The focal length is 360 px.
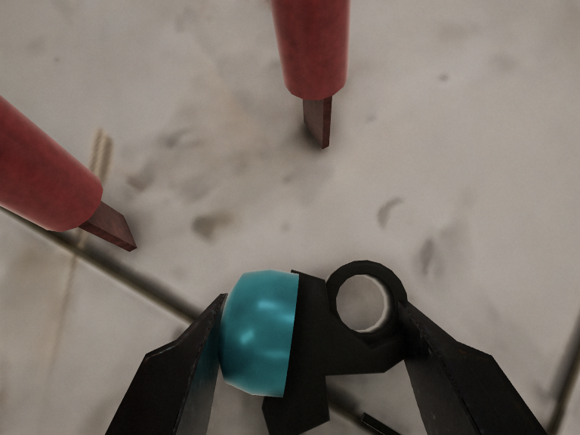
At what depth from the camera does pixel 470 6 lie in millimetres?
161

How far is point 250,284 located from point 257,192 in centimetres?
5.9

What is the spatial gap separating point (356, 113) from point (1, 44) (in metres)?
0.16

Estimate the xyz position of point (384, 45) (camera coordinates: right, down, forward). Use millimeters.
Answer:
(41, -75, 157)

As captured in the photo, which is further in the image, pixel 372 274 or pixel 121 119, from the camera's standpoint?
pixel 121 119

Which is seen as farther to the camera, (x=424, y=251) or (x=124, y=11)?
(x=124, y=11)

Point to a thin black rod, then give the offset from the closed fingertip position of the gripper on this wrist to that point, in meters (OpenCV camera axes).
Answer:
(367,417), offset (0.020, 0.043, 0.010)

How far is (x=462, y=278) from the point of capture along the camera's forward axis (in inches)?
5.34

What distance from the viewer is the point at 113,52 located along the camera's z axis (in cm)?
15.6

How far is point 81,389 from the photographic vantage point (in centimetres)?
12.8

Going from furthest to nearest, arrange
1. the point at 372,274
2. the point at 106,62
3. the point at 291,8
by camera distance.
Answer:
the point at 106,62
the point at 372,274
the point at 291,8

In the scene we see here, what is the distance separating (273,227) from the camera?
5.50 inches

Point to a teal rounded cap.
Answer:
(290, 361)

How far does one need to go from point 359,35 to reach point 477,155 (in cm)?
7.2

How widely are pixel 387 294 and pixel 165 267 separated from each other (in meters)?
0.08

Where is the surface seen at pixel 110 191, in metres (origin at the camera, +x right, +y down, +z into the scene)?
(-0.071, -0.010, 0.143)

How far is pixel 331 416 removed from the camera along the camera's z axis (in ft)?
0.41

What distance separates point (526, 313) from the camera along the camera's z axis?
0.13 metres

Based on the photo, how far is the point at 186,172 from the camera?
14.4 cm
